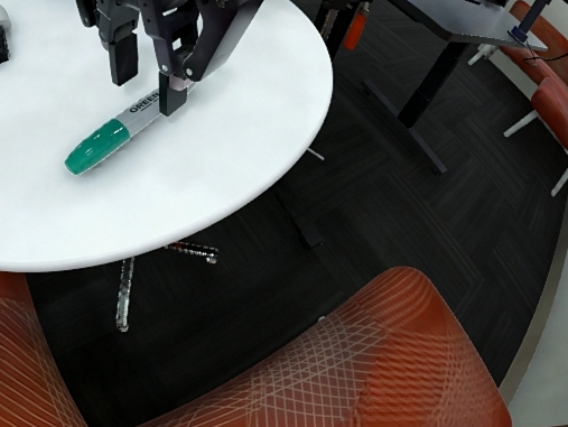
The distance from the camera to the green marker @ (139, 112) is 20.7 centimeters.
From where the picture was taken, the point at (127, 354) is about 73.7 centimeters away.
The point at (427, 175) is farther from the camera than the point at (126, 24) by 124.2 centimeters.
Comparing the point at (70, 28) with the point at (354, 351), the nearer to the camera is the point at (70, 28).
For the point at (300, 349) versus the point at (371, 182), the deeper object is the point at (371, 182).
